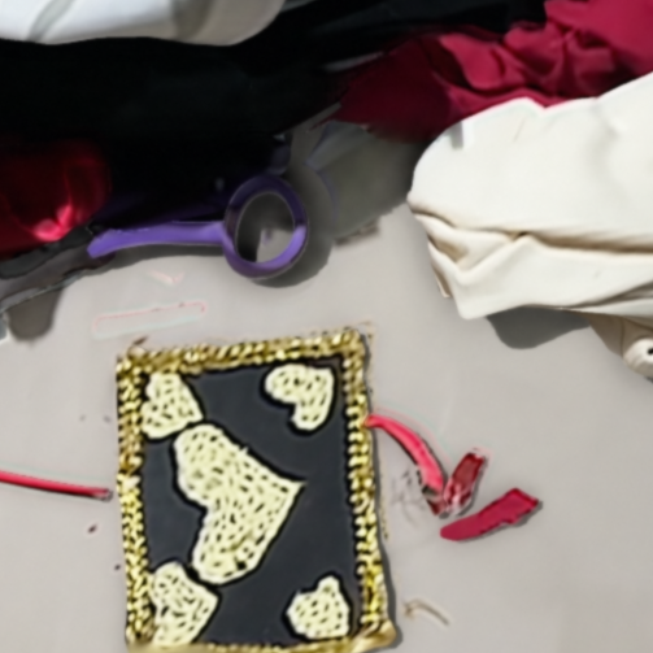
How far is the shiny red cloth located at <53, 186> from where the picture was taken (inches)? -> It's 13.7 inches away.
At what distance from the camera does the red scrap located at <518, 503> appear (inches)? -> Around 14.0 inches.
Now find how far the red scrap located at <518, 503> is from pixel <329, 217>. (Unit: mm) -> Straight line: 134 millimeters.
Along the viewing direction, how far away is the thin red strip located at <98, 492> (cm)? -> About 35.7 centimeters.
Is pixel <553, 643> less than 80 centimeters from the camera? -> Yes.
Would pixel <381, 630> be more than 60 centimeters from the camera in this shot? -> No.
